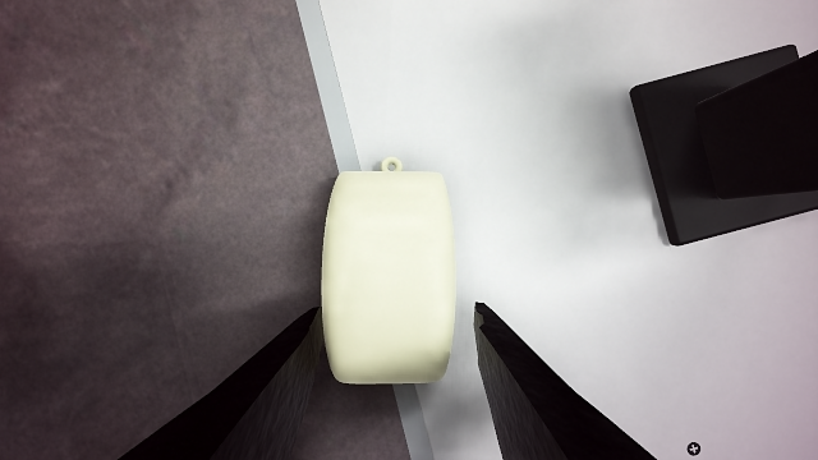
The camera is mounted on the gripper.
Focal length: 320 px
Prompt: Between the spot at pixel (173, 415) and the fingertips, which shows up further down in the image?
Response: the spot at pixel (173, 415)

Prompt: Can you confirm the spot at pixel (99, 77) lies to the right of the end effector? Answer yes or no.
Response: no

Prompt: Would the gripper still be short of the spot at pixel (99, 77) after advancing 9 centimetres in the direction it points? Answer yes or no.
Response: no

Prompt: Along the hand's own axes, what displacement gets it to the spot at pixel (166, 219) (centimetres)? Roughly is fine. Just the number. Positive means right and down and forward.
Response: -9, -2, 3

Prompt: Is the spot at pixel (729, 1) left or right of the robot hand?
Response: right

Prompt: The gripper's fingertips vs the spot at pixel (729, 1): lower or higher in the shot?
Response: lower

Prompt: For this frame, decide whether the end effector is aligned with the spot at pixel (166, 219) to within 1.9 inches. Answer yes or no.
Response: no

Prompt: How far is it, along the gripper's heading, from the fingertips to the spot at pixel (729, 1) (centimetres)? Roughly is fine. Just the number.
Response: 7

